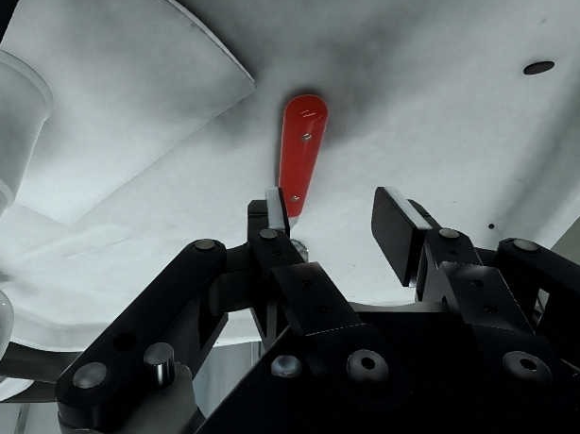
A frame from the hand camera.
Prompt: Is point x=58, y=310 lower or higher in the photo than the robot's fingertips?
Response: lower

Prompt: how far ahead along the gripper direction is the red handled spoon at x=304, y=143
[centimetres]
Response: around 1.5 centimetres

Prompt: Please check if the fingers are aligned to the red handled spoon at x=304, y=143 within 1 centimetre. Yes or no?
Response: no

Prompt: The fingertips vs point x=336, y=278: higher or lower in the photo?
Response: higher

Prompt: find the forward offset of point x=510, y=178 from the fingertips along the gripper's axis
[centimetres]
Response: around 5.1 centimetres

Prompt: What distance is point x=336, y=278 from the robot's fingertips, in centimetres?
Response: around 19.2 centimetres

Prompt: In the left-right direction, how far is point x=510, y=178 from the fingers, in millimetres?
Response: 105 millimetres to the right

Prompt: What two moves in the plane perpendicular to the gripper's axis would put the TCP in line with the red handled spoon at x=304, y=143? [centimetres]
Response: 0.8 centimetres to the left; 2.3 centimetres up

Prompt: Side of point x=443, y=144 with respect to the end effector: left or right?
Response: right

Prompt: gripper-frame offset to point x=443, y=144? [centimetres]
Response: 5.9 centimetres to the right; 1.8 centimetres up; 3.4 centimetres forward

